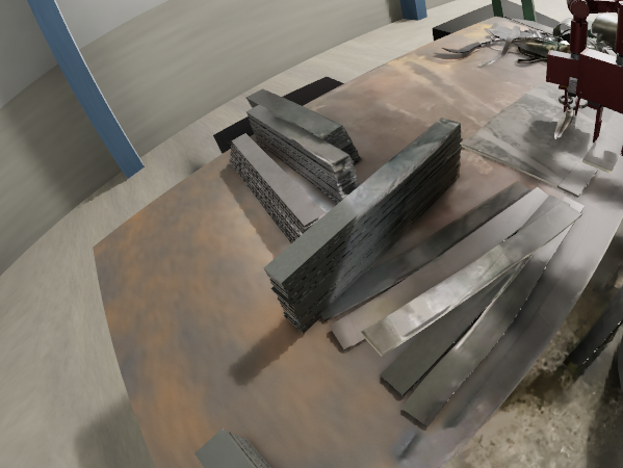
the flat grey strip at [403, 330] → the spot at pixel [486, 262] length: 0.203 metres.
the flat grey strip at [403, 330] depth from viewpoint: 0.506 metres.
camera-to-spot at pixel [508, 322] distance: 0.493 metres.
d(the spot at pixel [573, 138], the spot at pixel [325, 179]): 0.650 metres.
